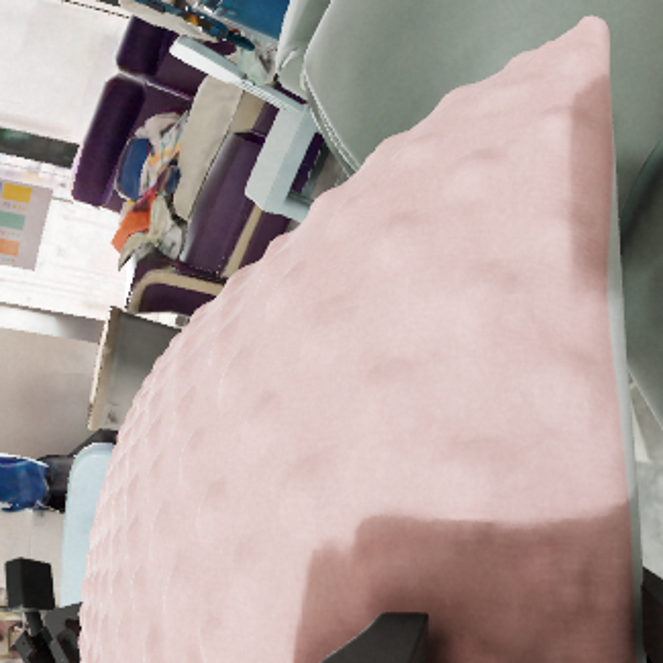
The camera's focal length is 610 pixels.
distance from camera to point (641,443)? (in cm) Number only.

72

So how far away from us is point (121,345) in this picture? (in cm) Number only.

190

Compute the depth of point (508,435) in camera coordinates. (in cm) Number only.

8

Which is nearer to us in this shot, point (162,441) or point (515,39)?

point (162,441)

